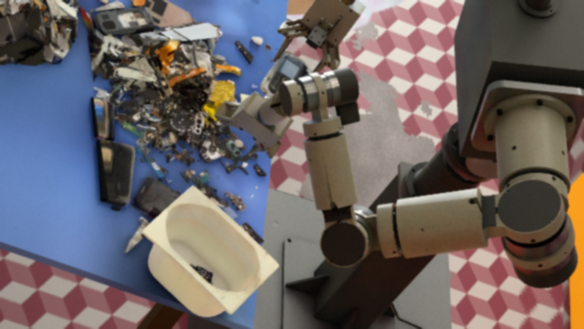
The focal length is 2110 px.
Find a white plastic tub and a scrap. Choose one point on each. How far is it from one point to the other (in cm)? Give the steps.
White plastic tub: at (198, 222), depth ~ 361.5 cm
Scrap: at (188, 58), depth ~ 382.9 cm
Gap in the image plane ~ 29.2 cm
Depth gap = 382.9 - 361.5 = 21.4 cm
Distance = sqrt(gap in the image plane**2 + depth gap**2) = sqrt(29.2**2 + 21.4**2) = 36.2 cm
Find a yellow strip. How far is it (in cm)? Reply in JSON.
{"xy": [216, 92], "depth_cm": 384.3}
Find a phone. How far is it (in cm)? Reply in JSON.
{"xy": [115, 189], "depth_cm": 364.1}
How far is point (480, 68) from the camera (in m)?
3.64
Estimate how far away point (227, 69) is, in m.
3.92
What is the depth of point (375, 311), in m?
4.29
